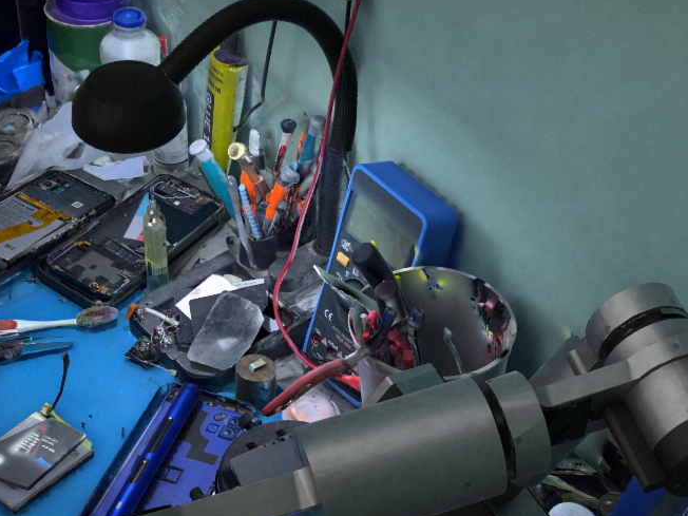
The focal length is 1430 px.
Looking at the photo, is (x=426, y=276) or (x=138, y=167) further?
(x=138, y=167)

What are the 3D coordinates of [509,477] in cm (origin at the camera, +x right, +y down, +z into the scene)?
(8.1, 10.8, 70.0)

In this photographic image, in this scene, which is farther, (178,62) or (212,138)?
(212,138)

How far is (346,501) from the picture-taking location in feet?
2.153

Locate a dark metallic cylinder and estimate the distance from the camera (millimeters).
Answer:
(248, 390), 1126 millimeters

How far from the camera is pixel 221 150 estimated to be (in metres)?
1.283

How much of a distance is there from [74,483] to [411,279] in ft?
0.972

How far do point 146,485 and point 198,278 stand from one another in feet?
0.732

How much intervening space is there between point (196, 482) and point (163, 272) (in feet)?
0.699

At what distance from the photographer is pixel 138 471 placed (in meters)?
1.060

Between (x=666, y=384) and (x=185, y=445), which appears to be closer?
(x=666, y=384)

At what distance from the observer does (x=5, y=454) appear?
1.081 m

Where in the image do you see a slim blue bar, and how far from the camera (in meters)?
(159, 437), 1.086 meters

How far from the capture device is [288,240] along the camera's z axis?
1217mm

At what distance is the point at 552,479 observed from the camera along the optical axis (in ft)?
3.432

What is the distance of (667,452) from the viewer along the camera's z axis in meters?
0.676

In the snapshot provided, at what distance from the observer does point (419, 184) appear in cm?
109.5

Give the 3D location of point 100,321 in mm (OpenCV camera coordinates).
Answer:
(-202, 53, 1192)

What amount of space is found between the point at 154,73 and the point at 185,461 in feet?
0.984
